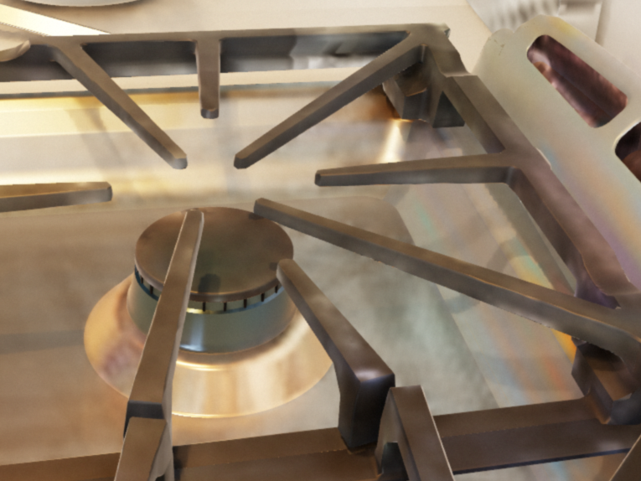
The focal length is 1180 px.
Question: Tell me the distance between the spot at x=91, y=28 and the spot at x=154, y=86.
Options: 5.4 in | 2.5 in
Answer: 2.5 in

Question: camera distance: the spot at x=290, y=301 less than the spot at x=154, y=86?
Options: No | Yes
Answer: Yes

Question: Range to the spot at x=330, y=442?
Options: 25.8 in | 15.1 in
Answer: 15.1 in

Question: Can you tell how far the spot at x=436, y=114 is from the camera?
Options: 32.5 in | 22.7 in | 46.5 in | 66.4 in
Answer: 22.7 in

